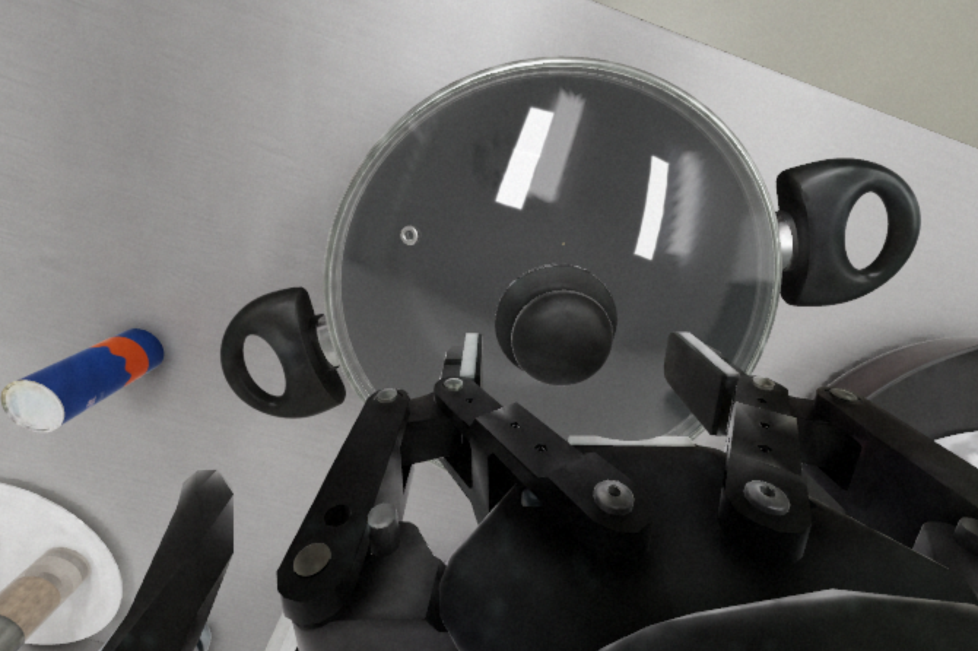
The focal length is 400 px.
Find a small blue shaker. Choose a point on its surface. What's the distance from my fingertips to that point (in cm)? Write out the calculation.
Where the fingertips would meet: at (571, 346), depth: about 16.9 cm
Small blue shaker: at (95, 371), depth: about 29.1 cm
Ahead = object depth - fingertip depth = 29.1 - 16.9 = 12.2 cm
Right of the fingertips: about -32.1 cm
Down from the fingertips: about 3.8 cm
Distance = sqrt(ahead^2 + right^2 + down^2) = sqrt(12.2^2 + (-32.1)^2 + 3.8^2) = 34.5 cm
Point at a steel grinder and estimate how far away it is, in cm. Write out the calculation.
Pixel: (51, 583)
Edges: (20, 573), (56, 609)
Size in the image = sqrt((56 - 20)^2 + (609 - 573)^2) = 51 px
Actual size: about 4.9 cm
Distance = focal length * actual size / size in the image = 400 * 4.9 / 51 = 38.4 cm
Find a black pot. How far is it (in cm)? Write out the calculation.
Pixel: (822, 186)
Edges: (845, 157), (852, 300)
Size in the image = sqrt((852 - 845)^2 + (300 - 157)^2) = 143 px
Actual size: about 7.8 cm
Distance = focal length * actual size / size in the image = 400 * 7.8 / 143 = 21.8 cm
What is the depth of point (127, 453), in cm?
38.2
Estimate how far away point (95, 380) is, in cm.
28.9
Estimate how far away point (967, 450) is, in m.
0.354
